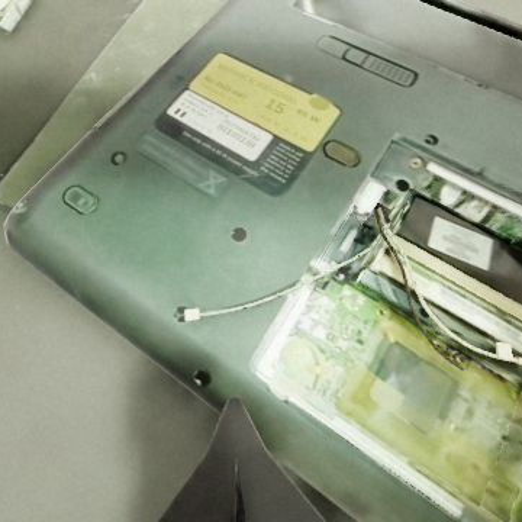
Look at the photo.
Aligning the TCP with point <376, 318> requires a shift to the right.
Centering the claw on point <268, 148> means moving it 1.7 cm to the right and 9.6 cm up.
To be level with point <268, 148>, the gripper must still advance 5.3 cm.
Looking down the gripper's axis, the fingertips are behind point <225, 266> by 2.4 cm.
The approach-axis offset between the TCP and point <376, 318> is 2.2 cm.
